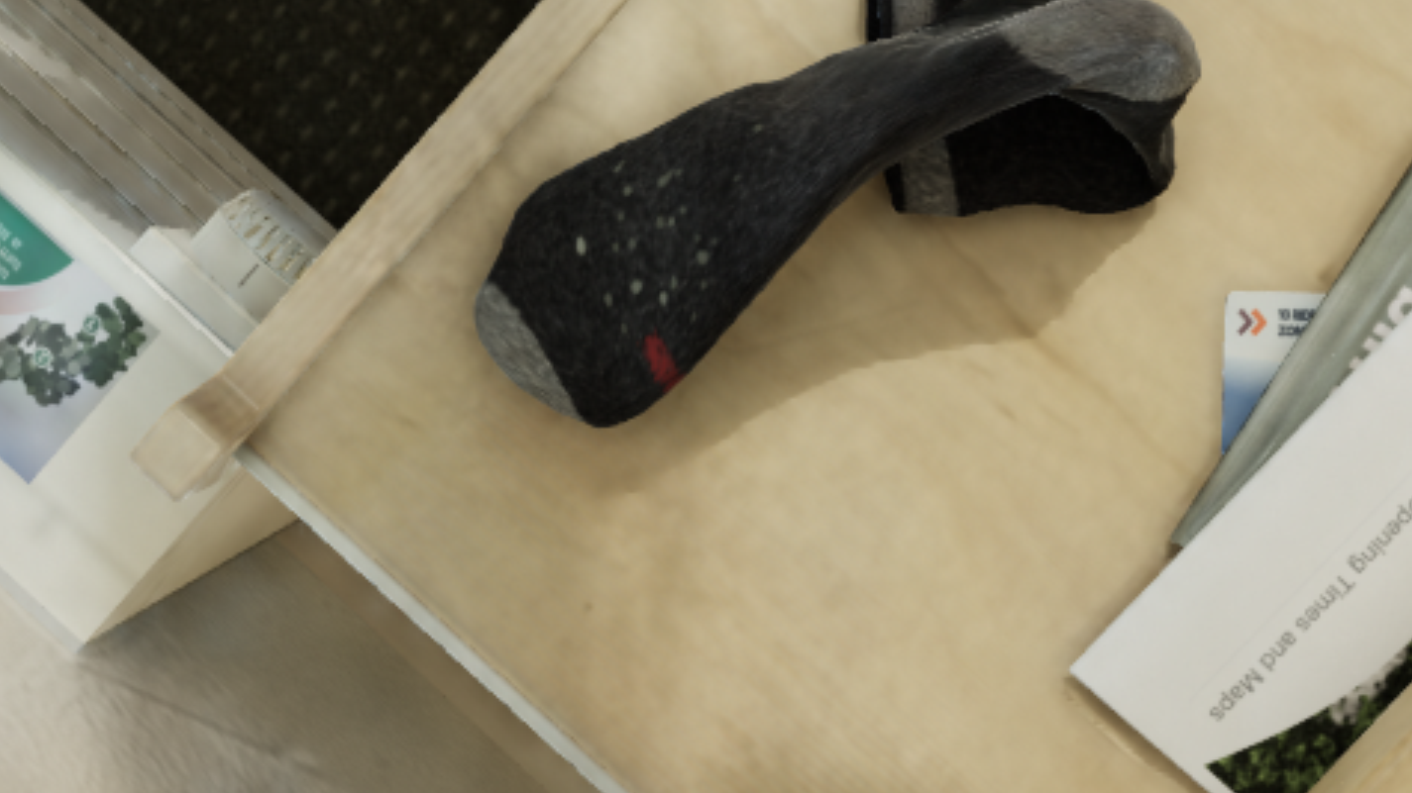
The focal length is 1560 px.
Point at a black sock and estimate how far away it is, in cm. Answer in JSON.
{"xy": [1021, 60], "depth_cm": 37.4}
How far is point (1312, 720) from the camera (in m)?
0.457
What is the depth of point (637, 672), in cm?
47.5
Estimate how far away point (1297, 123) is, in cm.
46.0
